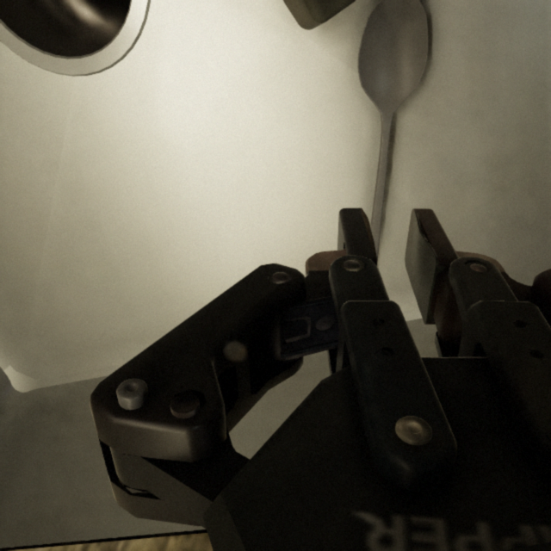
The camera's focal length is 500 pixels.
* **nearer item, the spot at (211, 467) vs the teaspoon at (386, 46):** The spot at (211, 467).
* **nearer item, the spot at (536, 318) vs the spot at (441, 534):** The spot at (441, 534).
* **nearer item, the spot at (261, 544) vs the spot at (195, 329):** The spot at (261, 544).
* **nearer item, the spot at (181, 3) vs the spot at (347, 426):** The spot at (347, 426).
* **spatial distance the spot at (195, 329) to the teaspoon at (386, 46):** 19.1 centimeters.
